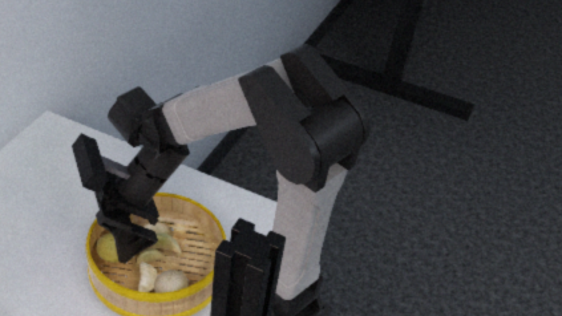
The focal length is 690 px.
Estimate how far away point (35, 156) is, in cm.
128.7
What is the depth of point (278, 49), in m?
2.55
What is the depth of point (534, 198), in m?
2.37
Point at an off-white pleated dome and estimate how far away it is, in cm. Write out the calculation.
Location: (180, 279)
Edges: (154, 282), (187, 278)
Apparent span = √((187 − 154)² + (282 − 278)²) = 33 px
Physical span ≈ 4.9 cm
Depth = focal length × physical span ÷ apparent span = 690 × 4.9 ÷ 33 = 102.5 cm
